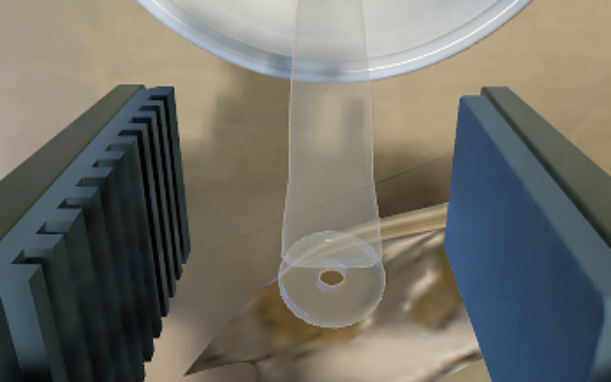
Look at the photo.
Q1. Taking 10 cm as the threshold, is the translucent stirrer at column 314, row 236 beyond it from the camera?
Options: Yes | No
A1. No

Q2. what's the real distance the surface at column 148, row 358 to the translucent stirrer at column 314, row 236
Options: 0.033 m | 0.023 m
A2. 0.023 m

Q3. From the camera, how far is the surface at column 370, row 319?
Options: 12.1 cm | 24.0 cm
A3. 24.0 cm

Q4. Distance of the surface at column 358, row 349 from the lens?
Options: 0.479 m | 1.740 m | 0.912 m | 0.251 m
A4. 0.251 m

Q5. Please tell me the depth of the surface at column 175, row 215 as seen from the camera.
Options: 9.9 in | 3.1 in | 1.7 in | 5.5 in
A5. 3.1 in

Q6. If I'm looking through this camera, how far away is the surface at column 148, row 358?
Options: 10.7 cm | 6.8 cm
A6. 6.8 cm

